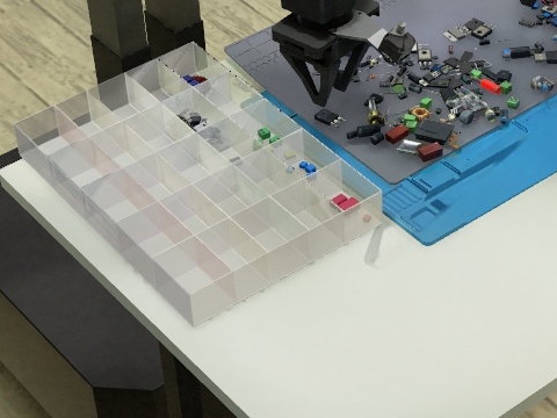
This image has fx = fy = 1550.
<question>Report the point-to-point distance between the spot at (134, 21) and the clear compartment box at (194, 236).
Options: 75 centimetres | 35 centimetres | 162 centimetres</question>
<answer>75 centimetres</answer>
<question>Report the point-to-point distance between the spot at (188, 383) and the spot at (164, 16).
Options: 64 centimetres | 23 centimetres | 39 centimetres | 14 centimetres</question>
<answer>64 centimetres</answer>
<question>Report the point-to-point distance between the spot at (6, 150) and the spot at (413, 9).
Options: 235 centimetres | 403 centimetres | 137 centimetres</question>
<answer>137 centimetres</answer>
